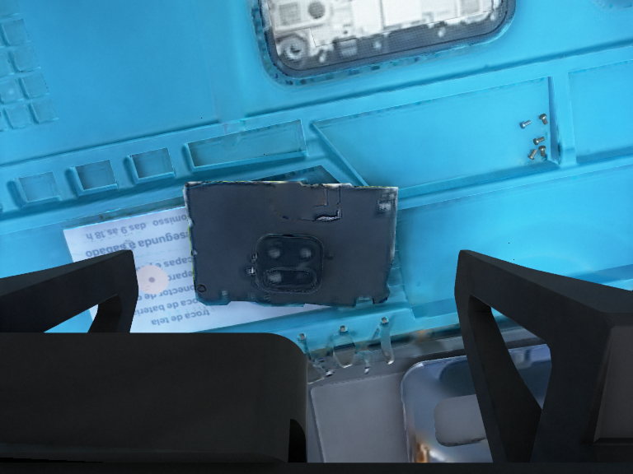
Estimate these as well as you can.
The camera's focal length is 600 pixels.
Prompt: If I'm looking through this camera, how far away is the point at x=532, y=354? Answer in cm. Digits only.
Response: 21.4

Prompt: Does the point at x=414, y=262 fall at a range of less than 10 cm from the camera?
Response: no

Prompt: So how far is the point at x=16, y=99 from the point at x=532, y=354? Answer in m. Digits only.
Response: 0.193

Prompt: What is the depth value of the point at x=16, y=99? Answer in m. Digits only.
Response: 0.187

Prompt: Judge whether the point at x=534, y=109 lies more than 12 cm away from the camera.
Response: yes

